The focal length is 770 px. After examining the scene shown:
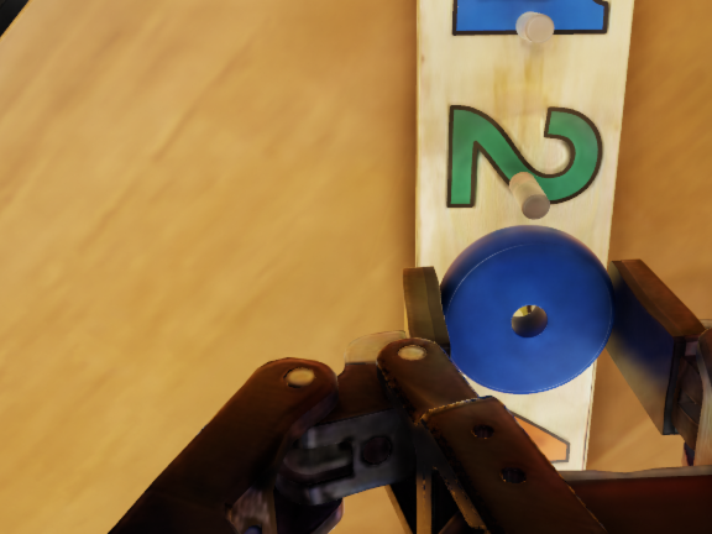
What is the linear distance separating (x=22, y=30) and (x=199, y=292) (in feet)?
0.28

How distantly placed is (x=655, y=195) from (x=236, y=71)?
12.5 cm

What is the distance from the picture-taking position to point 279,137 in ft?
0.70

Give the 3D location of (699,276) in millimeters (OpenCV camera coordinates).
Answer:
(104, 3, 231)

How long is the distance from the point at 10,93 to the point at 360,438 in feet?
0.49

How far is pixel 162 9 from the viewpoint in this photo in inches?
7.94

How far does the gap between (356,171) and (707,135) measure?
3.94 inches

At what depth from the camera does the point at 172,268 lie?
0.752 feet

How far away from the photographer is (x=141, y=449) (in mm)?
253

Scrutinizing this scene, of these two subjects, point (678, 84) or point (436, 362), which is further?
point (678, 84)

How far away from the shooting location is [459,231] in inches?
8.36

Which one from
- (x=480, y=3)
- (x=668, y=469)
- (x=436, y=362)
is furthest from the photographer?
(x=480, y=3)

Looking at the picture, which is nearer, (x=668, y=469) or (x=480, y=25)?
(x=668, y=469)

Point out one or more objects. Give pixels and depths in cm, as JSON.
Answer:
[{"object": "blue ring", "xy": [481, 313], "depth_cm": 16.0}]

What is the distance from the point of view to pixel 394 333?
14.5 centimetres

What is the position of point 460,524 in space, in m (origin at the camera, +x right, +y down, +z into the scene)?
(0.013, 0.031, 0.093)

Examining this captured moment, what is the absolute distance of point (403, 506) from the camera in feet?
0.41

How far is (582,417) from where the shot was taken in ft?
0.77
